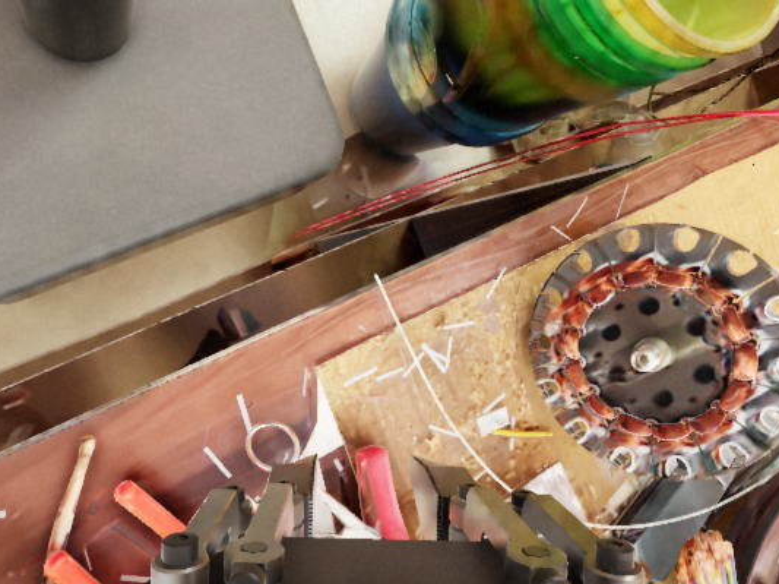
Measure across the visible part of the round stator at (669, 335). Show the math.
Actual size ≈ 13.2 cm
Edges: (669, 222), (669, 479)
Apparent size = 479 - 222 = 257 px
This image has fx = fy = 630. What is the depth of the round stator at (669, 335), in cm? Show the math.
Depth = focal length · actual size / apparent size = 630 · 13.2 / 257 = 32.4 cm
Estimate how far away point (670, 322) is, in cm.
31.9
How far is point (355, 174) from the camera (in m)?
1.161
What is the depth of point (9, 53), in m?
0.769
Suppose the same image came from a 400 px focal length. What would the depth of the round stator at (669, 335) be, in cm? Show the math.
Depth = focal length · actual size / apparent size = 400 · 13.2 / 257 = 20.5 cm
